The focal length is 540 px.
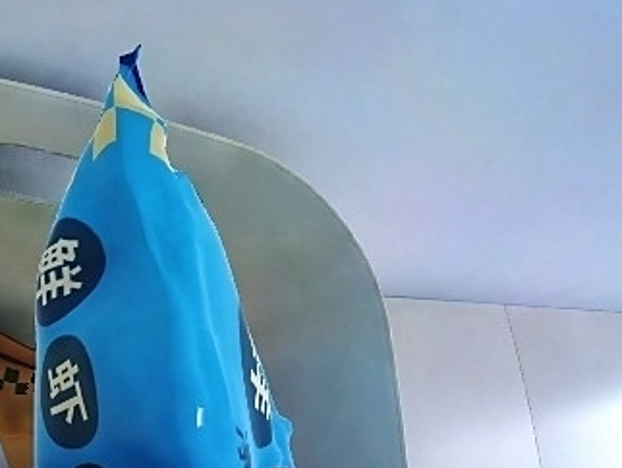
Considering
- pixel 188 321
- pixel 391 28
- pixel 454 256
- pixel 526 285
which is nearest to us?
pixel 188 321

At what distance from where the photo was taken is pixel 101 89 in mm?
152

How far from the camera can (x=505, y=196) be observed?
0.283m

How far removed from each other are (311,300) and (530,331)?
0.395 metres

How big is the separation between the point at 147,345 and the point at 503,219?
285 millimetres

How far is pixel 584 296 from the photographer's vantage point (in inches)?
22.03

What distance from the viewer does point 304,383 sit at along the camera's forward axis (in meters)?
0.189

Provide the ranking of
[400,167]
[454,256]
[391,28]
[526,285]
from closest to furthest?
[391,28] < [400,167] < [454,256] < [526,285]

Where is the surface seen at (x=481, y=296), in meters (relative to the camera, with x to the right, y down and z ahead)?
(0.151, 0.051, 0.461)

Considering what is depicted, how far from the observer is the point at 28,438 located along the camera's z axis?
0.177 meters

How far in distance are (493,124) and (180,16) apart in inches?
5.41

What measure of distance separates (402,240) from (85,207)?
25.1cm

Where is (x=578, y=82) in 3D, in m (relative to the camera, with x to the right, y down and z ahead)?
(0.110, -0.062, 0.199)

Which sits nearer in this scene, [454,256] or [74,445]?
[74,445]

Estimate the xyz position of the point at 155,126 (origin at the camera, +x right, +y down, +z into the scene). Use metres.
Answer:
(-0.023, -0.016, 0.078)

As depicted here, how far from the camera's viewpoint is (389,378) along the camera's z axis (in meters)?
0.162

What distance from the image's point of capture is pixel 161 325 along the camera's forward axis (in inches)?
2.48

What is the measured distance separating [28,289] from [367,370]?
15.0 cm

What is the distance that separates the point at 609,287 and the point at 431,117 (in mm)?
456

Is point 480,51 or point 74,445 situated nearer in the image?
point 74,445

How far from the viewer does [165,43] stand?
14.3 cm

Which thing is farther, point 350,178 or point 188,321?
point 350,178

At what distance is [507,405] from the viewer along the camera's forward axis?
437mm
